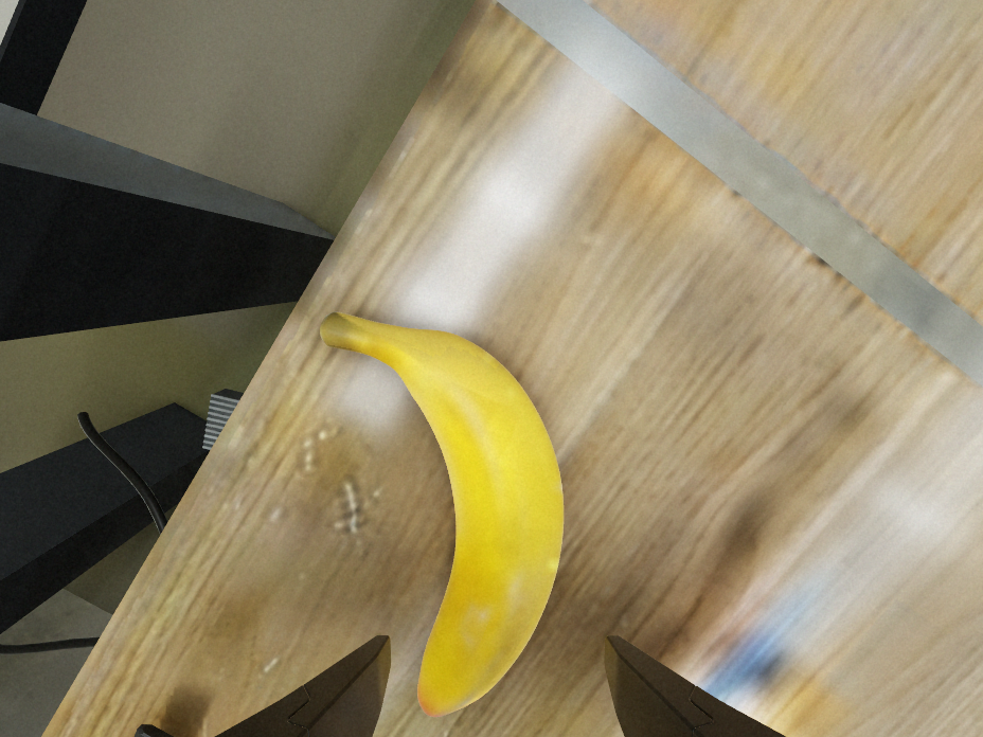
Relative to the gripper's current aim, how far over and up or down is the point at (479, 411)? Answer in a sentence.
The horizontal and vertical correction to target the point at (479, 411) is 0.2 inches to the left and 2.7 inches up.
Is the fingertip distance to the point at (934, 195) shorter than 4 inches? Write 1 for yes and 0 for no.
0
I need the distance from the fingertips to the toy banana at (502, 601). Answer in a sentence.
Measured at the fingertips, my distance to the toy banana is 0.6 inches.
How far away from the fingertips is the point at (752, 699)? Answer in a sentence.
The point at (752, 699) lies roughly 5.9 inches from the fingertips.
How far must the jaws travel forward to reach the level of the point at (479, 411)? Answer in a sentence.
The axial distance from the jaws to the point at (479, 411) is 0.6 inches.
